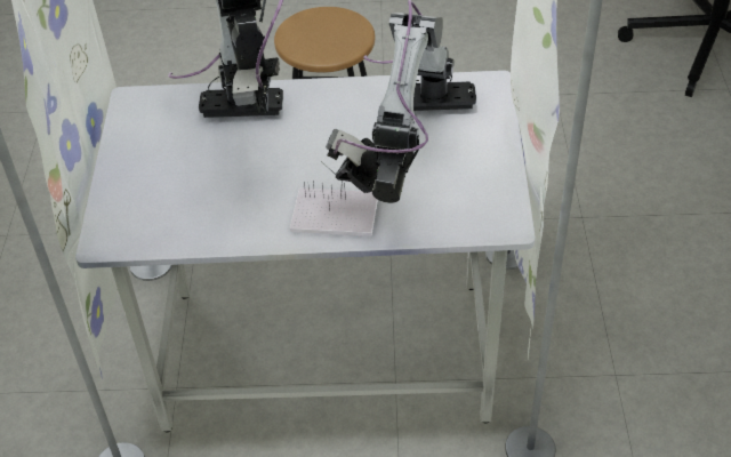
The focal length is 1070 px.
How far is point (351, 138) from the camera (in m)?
2.19
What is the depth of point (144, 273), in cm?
320.9
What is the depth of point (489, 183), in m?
2.39
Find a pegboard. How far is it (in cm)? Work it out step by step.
Pixel: (347, 217)
Edges: (294, 209), (375, 214)
Span in the image = sqrt((375 - 294)**2 + (214 - 209)**2) = 81 px
Actual span ~ 17.7 cm
Distance from the camera = focal length * actual span / span in the image = 1070 * 17.7 / 81 = 233.8 cm
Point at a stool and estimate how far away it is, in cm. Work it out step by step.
Pixel: (342, 35)
Edges: (274, 44), (374, 40)
Span in the image = sqrt((374 - 274)**2 + (44 - 40)**2) = 100 px
Actual span ~ 30.4 cm
Distance from the camera = focal length * actual span / span in the image = 1070 * 30.4 / 100 = 325.3 cm
